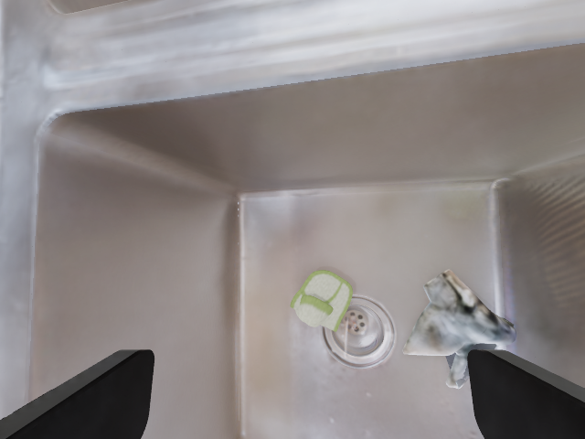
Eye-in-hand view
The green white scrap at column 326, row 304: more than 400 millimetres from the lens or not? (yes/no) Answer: No.
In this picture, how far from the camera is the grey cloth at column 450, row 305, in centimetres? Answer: 26.4 centimetres.
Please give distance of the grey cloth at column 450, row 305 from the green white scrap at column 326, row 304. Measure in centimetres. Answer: 17.4 centimetres.
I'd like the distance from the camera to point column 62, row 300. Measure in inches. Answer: 4.2 inches.
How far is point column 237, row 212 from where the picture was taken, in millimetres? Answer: 318 millimetres.
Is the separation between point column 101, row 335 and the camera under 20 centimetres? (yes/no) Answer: Yes.
